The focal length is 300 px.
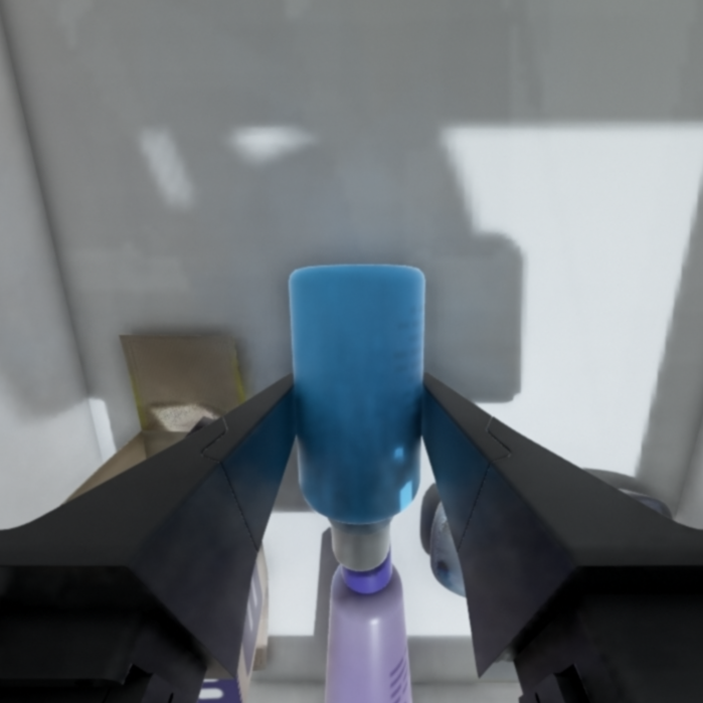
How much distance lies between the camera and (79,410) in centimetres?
14.0

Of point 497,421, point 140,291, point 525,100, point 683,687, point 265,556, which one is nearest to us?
point 683,687

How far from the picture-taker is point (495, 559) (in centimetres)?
5.9

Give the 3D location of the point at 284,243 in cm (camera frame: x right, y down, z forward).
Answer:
(-2.6, -4.3, 12.1)

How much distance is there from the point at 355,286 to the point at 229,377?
82mm

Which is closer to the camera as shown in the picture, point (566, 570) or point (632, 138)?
point (566, 570)

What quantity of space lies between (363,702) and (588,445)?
0.480 ft

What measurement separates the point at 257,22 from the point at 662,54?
141 mm

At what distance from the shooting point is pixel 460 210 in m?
0.11

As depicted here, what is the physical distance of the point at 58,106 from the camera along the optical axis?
0.367 feet

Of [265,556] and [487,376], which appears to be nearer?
[487,376]

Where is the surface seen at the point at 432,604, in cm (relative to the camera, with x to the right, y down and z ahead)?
(4.5, 13.5, 16.7)

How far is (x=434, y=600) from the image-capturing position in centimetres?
16.6

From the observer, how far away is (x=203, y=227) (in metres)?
0.12

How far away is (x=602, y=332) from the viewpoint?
123 mm

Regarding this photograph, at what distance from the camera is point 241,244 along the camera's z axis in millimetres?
122

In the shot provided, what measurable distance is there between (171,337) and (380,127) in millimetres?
115
